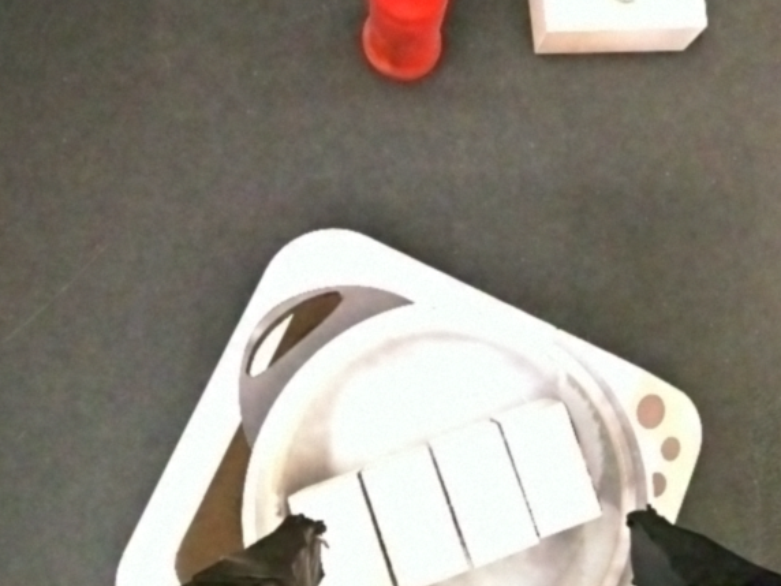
How much do the fingers need to go left or right to get in line with the white block near (410,511) in m?
=> Left: 0.019 m
alignment move for the white rectangular block near (619,7) in m?
=> Right: 0.059 m and up: 0.097 m
After a 0.1 m push forward along its pointing axis, is the end effector still shy of the white rectangular block near (619,7)? Yes or no?
=> Yes
In this image, is pixel (594,478) less than 0.2 m from the tips of the fingers? Yes or no?
=> Yes
how far do the fingers have to go forward to get to the white block near (410,511)
Answer in m.
=> 0.043 m
